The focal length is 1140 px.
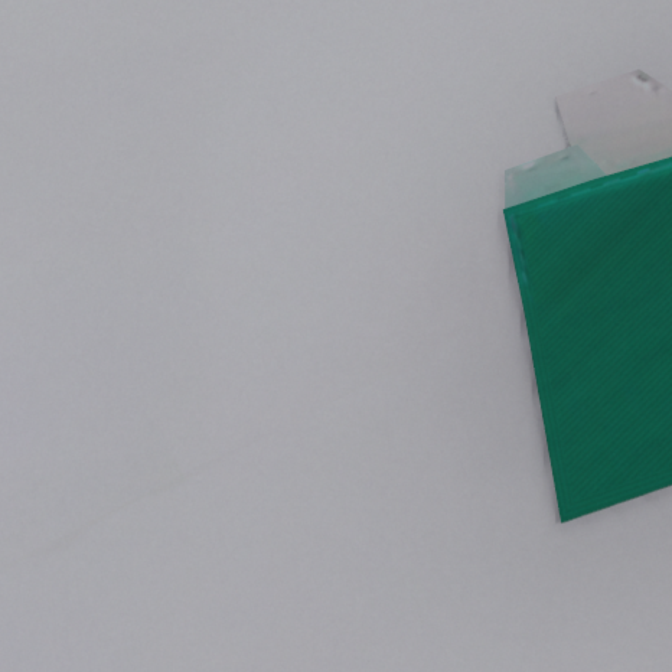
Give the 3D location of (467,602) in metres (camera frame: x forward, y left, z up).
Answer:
(0.254, -0.030, -0.060)

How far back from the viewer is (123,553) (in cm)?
29.1

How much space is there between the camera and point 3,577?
303mm

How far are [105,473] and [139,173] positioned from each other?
8.0 cm

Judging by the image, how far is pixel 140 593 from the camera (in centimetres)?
28.6

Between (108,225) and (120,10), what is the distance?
2.47 inches

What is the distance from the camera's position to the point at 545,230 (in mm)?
261

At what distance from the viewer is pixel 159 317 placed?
0.987 ft

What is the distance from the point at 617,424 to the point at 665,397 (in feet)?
0.039

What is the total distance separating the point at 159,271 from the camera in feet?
0.997

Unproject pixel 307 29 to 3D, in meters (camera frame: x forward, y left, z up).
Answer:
(0.302, 0.007, 0.080)

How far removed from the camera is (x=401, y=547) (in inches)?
10.33

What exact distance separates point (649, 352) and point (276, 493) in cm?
9.6

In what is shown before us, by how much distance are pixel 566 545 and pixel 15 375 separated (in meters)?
0.156

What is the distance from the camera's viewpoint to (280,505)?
0.276m

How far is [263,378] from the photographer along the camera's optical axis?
0.285m

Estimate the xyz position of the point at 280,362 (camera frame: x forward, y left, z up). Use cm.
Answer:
(28.4, 1.3, -0.7)
